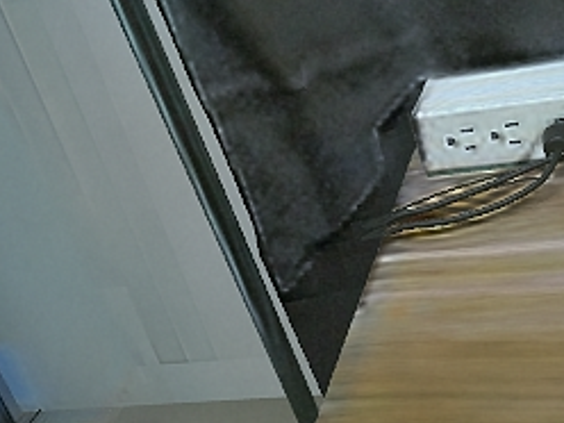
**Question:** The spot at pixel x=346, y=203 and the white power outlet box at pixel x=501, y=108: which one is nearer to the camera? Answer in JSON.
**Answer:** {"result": "white power outlet box at pixel x=501, y=108"}

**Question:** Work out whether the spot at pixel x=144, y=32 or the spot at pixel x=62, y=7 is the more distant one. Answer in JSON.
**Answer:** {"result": "spot at pixel x=62, y=7"}

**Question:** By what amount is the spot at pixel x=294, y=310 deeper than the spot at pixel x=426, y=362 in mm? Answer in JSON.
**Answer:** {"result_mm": 333}

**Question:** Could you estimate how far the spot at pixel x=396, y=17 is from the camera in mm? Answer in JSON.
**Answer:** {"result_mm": 671}

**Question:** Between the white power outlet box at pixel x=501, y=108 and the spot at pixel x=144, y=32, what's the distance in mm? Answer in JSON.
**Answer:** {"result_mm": 261}

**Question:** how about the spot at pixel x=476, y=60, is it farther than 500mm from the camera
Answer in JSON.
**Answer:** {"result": true}

